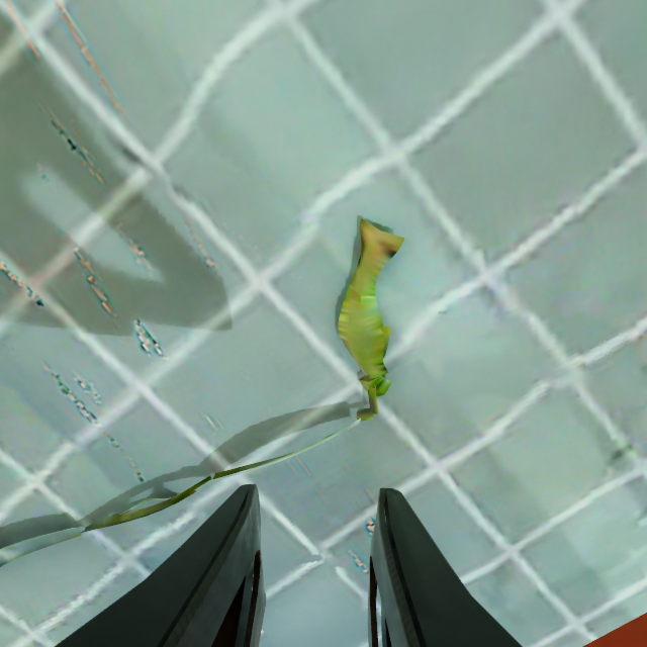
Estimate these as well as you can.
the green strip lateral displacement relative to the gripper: Right: 0.012 m
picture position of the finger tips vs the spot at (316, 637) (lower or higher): Higher
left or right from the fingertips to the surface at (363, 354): Right
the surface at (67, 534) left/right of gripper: Left
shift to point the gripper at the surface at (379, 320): Right: 0.015 m, up: 0.022 m
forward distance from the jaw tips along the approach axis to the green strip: 0.045 m
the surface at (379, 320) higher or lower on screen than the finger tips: Higher
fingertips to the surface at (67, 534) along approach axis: 0.038 m
